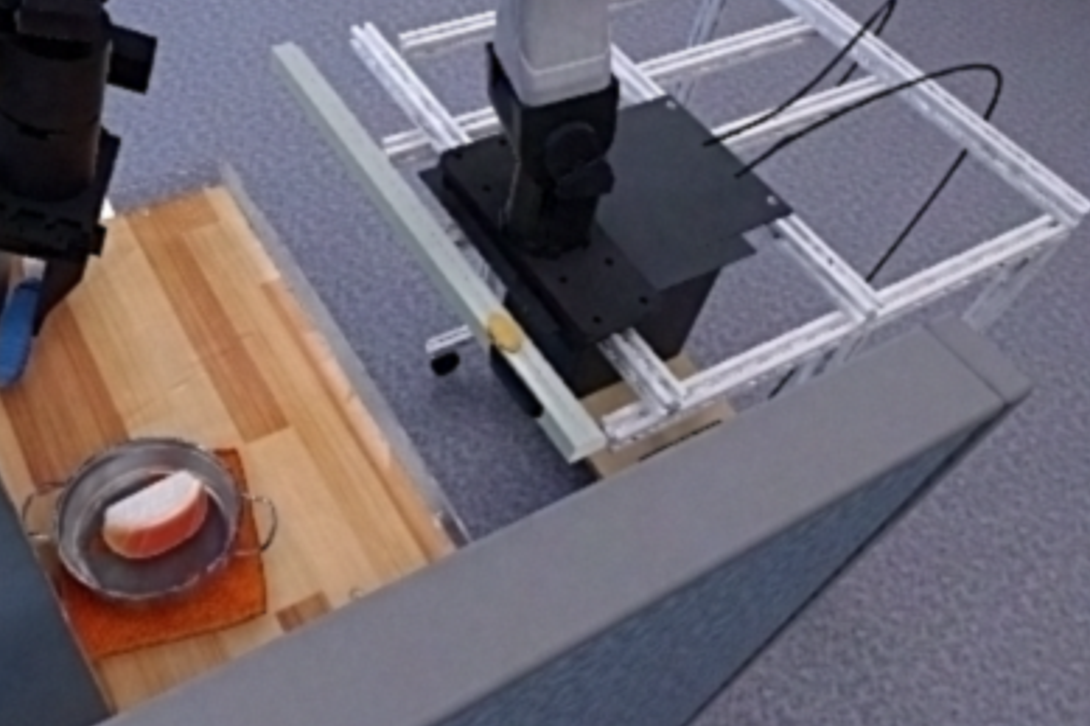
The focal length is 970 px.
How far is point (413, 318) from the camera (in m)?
1.46
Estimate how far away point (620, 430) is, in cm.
65.4
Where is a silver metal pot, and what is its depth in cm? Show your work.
Pixel: (74, 511)
Edges: (71, 571), (229, 466)
Span in pixels = √((229 - 71)² + (571 - 466)²) = 190 px
Physical span ≈ 9.8 cm
Distance from the camera = focal length × physical span / span in pixels = 970 × 9.8 / 190 = 50.0 cm
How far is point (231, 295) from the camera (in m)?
0.67
